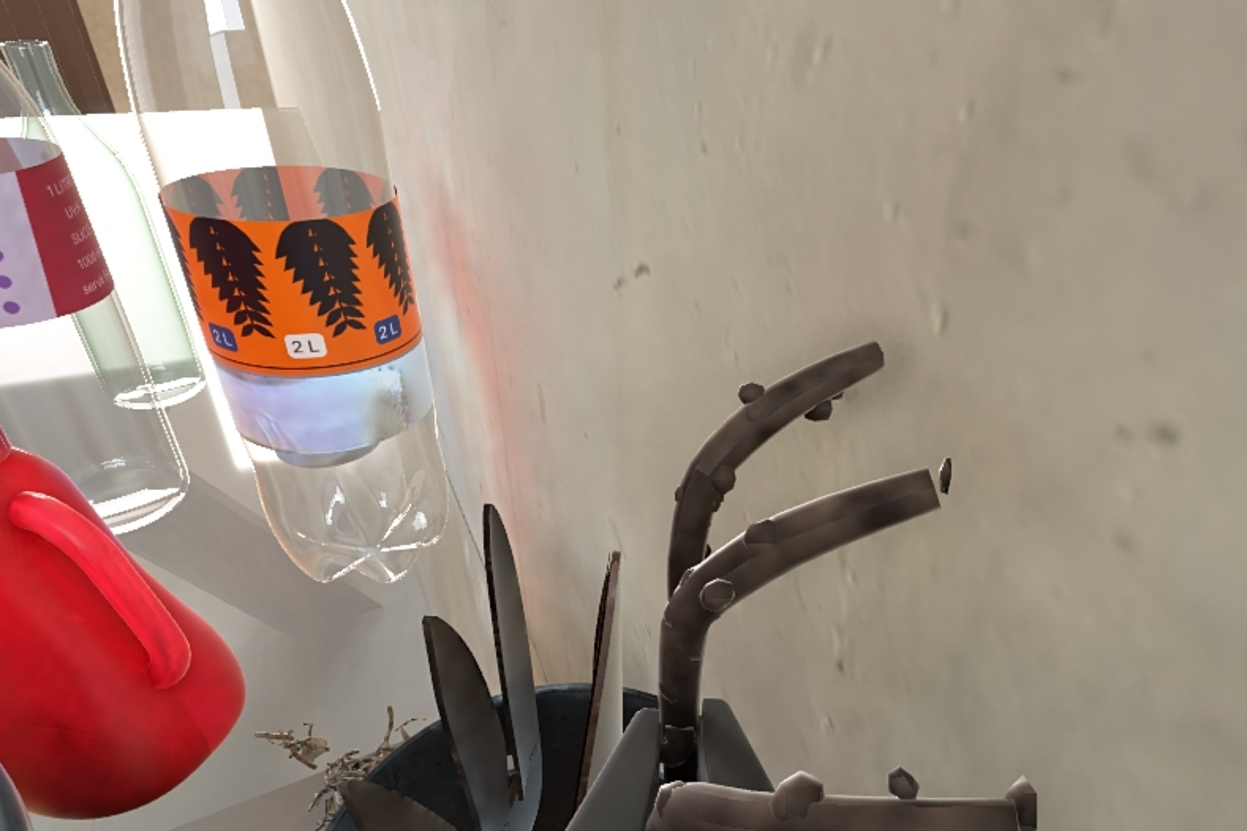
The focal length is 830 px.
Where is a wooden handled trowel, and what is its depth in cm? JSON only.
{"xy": [604, 740], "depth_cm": 12.8}
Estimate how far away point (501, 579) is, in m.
0.159
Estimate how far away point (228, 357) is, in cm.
39.2
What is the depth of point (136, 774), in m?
0.357
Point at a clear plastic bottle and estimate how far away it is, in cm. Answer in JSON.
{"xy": [261, 86], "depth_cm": 32.7}
